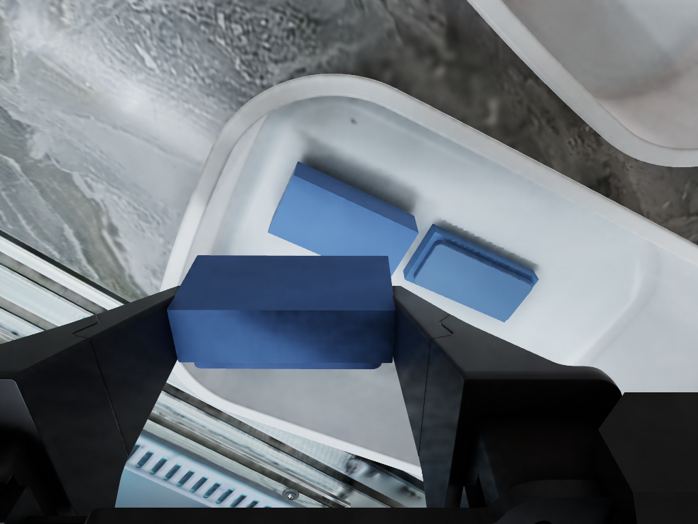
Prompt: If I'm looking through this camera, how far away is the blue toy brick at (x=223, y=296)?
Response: 143 millimetres

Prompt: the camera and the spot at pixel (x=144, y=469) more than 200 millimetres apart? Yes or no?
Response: Yes

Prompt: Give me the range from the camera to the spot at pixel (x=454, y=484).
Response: 99 millimetres

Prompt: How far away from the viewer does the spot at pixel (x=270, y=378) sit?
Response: 252 millimetres

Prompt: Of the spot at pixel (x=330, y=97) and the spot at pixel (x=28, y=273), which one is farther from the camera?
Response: The spot at pixel (x=28, y=273)

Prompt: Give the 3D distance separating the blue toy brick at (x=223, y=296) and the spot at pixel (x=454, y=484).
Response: 80 millimetres

